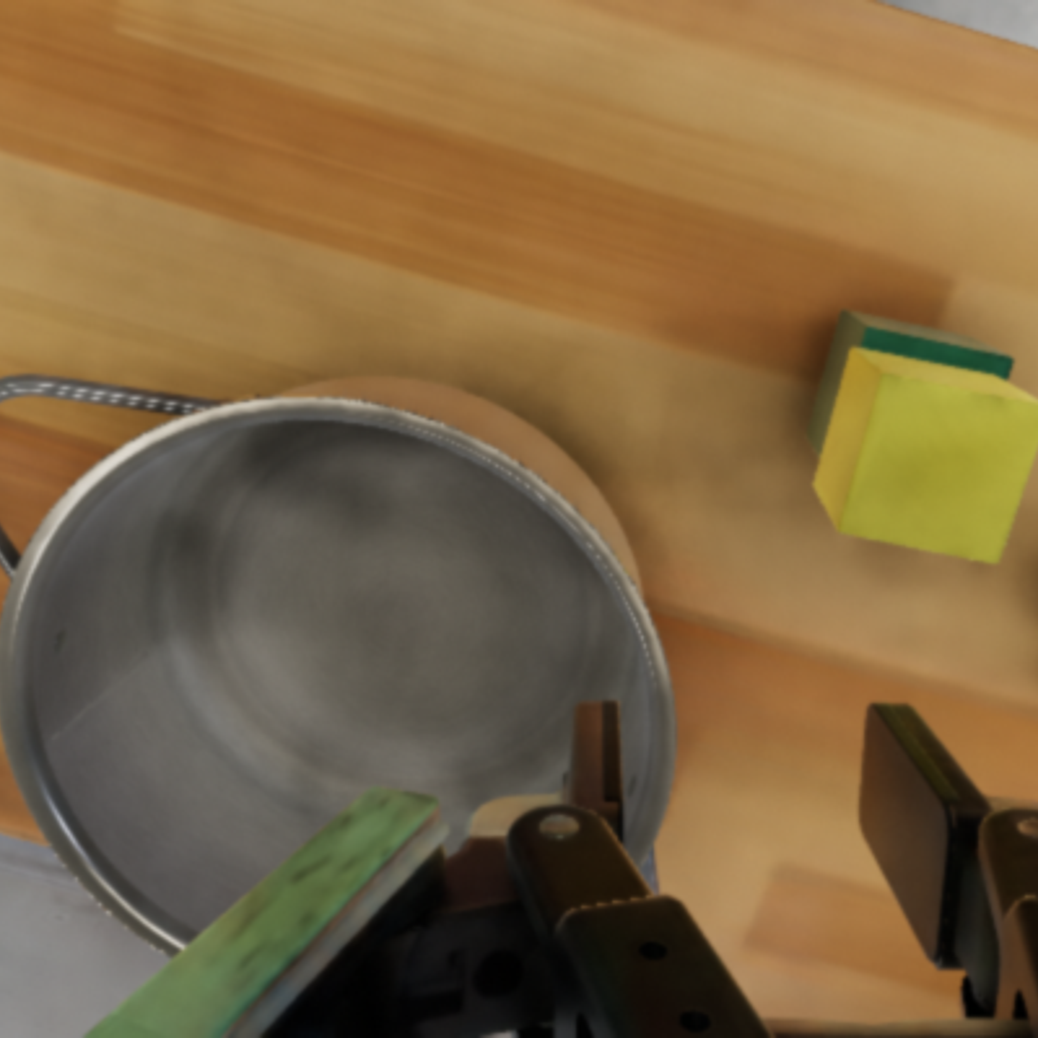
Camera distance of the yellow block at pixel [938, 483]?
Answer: 183 mm
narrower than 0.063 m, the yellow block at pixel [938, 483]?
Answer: yep
